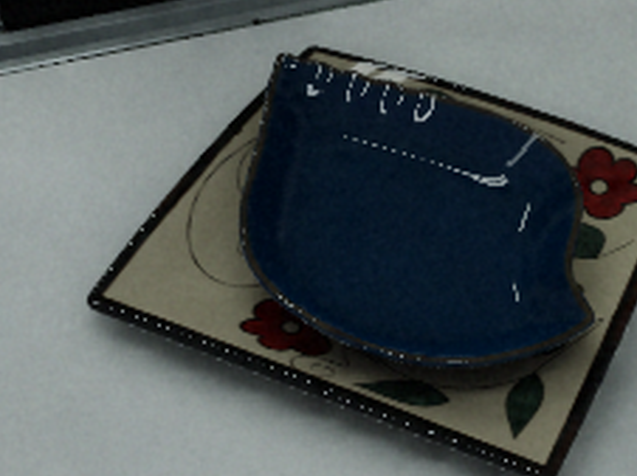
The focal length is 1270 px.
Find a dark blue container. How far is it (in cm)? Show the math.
Location: (359, 249)
Endpoints: (245, 180), (571, 268)
Apparent size = √((571 − 245)² + (268 − 180)²) = 338 px
Actual size ≈ 15.0 cm
Depth = focal length × actual size ÷ apparent size = 1270 × 15.0 ÷ 338 = 56.4 cm
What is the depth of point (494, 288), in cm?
56.2
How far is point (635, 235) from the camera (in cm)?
59.5
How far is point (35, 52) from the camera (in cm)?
68.4
